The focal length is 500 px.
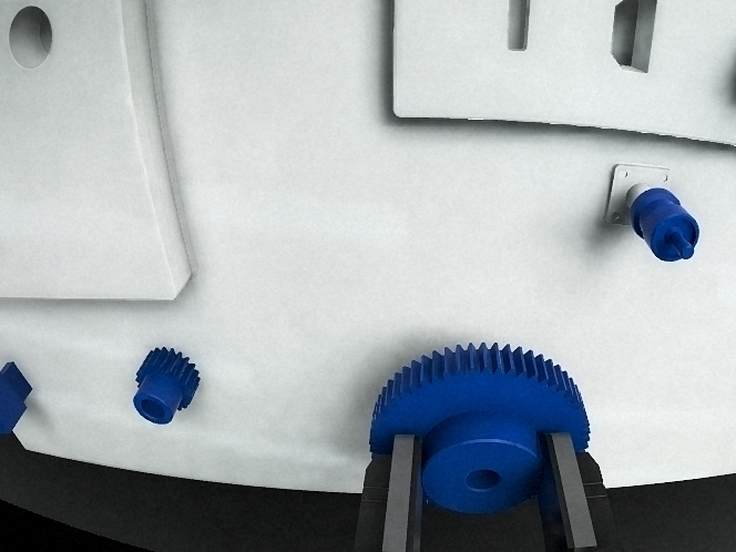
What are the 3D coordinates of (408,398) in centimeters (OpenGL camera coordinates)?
(1.0, -3.1, -12.3)

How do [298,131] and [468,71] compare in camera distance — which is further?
[298,131]

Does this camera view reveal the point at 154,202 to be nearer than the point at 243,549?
Yes

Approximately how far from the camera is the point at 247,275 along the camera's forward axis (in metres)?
0.150

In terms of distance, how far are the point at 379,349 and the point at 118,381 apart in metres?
0.111

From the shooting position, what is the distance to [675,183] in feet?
0.388

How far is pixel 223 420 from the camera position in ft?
0.619

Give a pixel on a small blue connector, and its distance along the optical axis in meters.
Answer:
[665, 216], 0.098 meters

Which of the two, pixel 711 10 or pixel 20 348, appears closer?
pixel 711 10

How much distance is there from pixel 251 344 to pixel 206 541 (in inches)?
7.09

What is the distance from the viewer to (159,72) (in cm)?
11.9

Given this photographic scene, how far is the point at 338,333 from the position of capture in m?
0.158

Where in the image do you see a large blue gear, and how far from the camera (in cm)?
(481, 429), 11.6 cm

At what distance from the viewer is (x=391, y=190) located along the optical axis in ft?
0.429

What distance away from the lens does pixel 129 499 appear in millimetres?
250

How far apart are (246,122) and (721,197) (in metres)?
0.134

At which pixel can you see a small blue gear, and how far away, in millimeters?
(176, 387), 164 millimeters

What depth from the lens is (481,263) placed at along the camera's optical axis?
139 millimetres

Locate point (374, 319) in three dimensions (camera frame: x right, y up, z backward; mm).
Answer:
(2, -13, -154)

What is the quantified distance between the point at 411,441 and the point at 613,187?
86 millimetres
